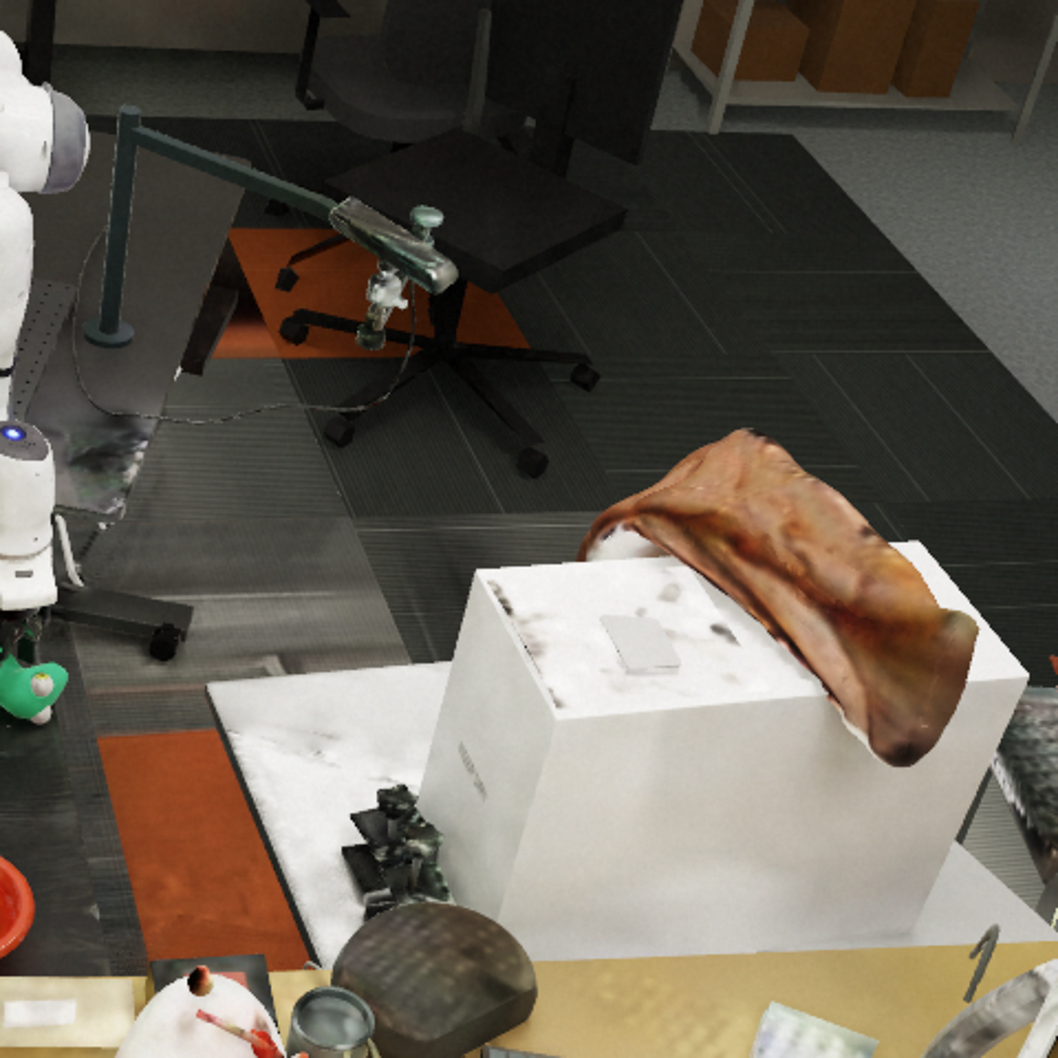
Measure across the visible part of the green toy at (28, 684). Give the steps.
Physical size ≈ 6.5 cm
Endpoints: (14, 716), (38, 665)
Apparent size = √((38 - 14)² + (716 - 665)²) = 56 px
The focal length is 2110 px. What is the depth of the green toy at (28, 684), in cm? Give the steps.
Distance = focal length · physical size / apparent size = 2110 · 6.5 / 56 = 244.9 cm
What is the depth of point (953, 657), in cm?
215.5
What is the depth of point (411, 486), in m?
4.36
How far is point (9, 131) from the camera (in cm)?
214.7
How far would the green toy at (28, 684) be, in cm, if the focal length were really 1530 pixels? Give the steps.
Distance = focal length · physical size / apparent size = 1530 · 6.5 / 56 = 177.6 cm
